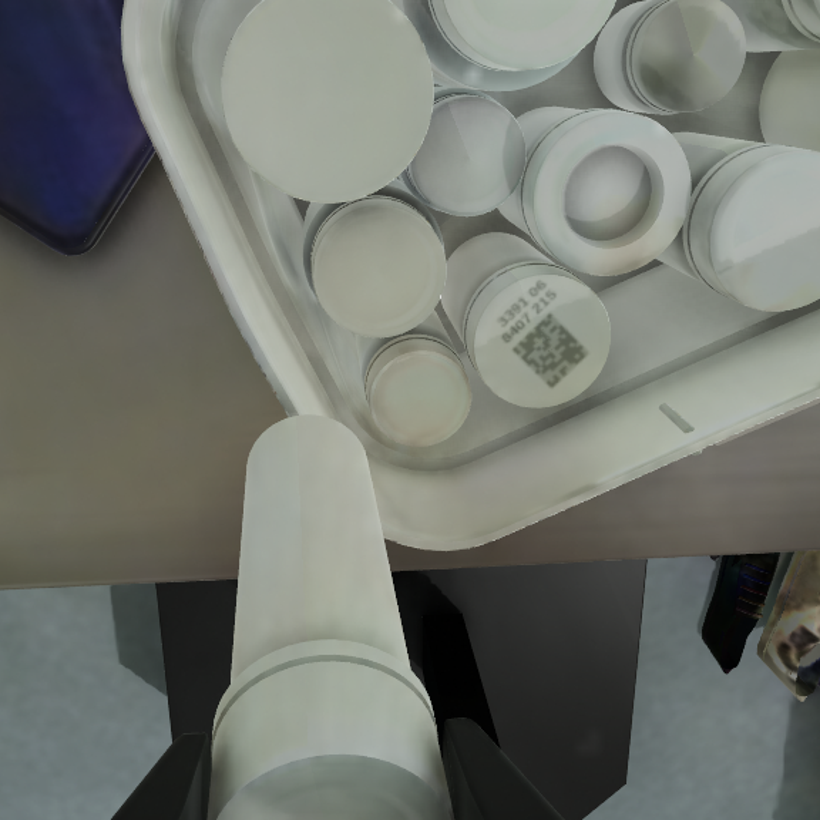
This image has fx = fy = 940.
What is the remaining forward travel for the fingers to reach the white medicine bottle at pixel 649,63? Looking down the gripper's axis, the fingertips are behind the white medicine bottle at pixel 649,63 by 157 mm.
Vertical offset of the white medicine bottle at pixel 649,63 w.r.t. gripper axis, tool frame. In the eye-in-hand camera, the up/down gap between the gripper's aim and the white medicine bottle at pixel 649,63 is 64 mm up.
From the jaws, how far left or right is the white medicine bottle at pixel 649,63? The left-right offset of the white medicine bottle at pixel 649,63 with respect to the end effector is 82 mm to the right.
